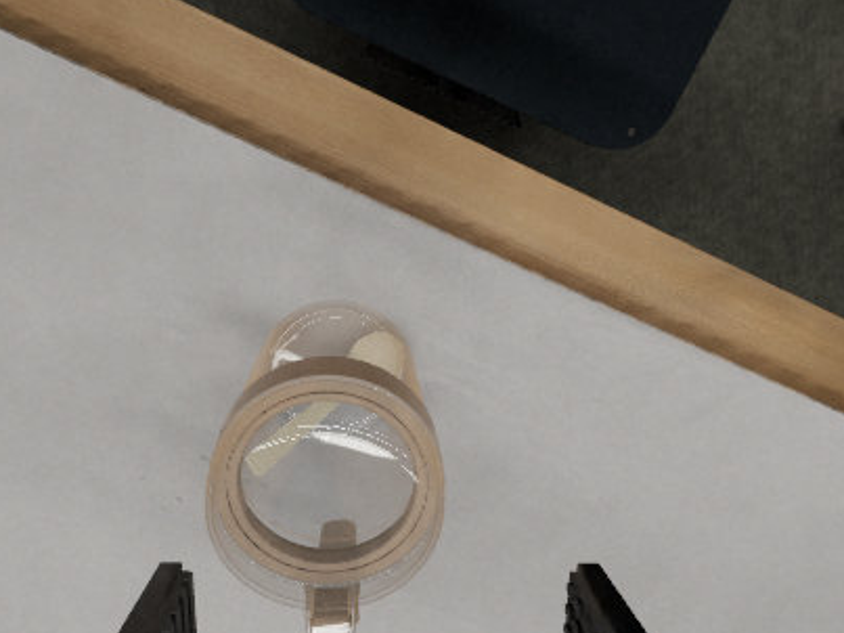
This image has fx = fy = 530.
With 80mm more along my pointing direction, would I still be short of pixel (x=243, y=231)? (Y/N) Y.
How far apart sideways are the gripper tips and the clear jar, and in what direction? To be in line with the clear jar, the fingertips should slide 20mm left.
How far sideways must you move the gripper to be aligned with pixel (x=243, y=231)? Laterally, pixel (x=243, y=231) lies away from the gripper tips by 61mm left.
Lateral shift needed to align the end effector with pixel (x=254, y=185)? The horizontal offset in the image from the tool tip to pixel (x=254, y=185) is 55mm left.
How far must the end effector move forward until its tips are level with the clear jar? Measured along the approach axis, the fingertips are short of the clear jar by 25mm.
Along the gripper's pointing direction, would pixel (x=254, y=185) lie beyond a 300mm advance? (Y/N) N.
